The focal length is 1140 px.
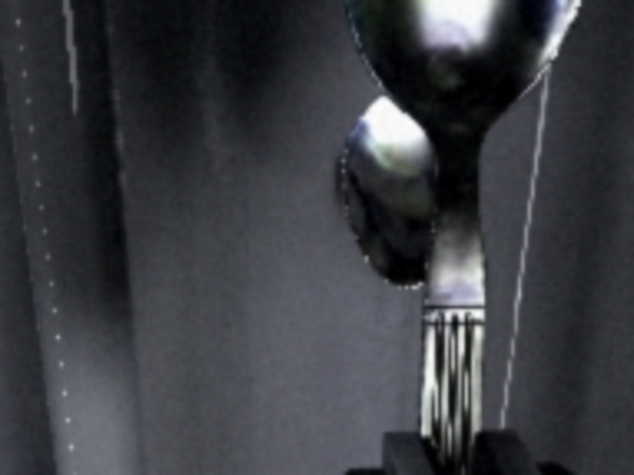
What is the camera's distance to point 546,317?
273mm

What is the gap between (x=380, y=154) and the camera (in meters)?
0.259

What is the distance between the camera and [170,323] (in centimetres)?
20.4

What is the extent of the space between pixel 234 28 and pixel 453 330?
0.314 ft

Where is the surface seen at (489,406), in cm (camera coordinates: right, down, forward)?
(4.4, 4.4, 29.4)

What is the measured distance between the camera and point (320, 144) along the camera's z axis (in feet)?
0.841

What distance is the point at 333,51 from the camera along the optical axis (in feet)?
0.811

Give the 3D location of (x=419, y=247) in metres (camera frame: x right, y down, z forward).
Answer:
(0.023, 0.002, 0.259)

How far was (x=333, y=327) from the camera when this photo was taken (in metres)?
0.283

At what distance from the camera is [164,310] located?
197mm

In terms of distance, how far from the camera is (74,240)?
0.159 meters

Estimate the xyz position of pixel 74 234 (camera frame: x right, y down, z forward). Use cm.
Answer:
(-3.4, 0.0, 15.8)

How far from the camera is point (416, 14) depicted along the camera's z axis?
0.492 ft
